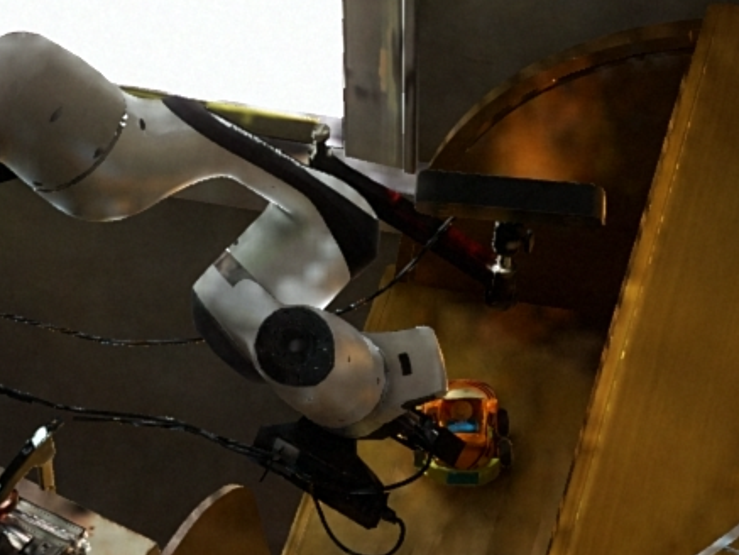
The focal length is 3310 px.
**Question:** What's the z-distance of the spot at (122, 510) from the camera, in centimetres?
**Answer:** About 405 centimetres.

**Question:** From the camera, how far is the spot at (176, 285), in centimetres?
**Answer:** Maybe 377 centimetres.

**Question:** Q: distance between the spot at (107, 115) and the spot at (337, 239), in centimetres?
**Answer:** ~27 centimetres

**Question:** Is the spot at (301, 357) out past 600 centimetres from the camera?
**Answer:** no

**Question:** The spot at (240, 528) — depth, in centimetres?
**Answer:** Roughly 326 centimetres from the viewpoint.

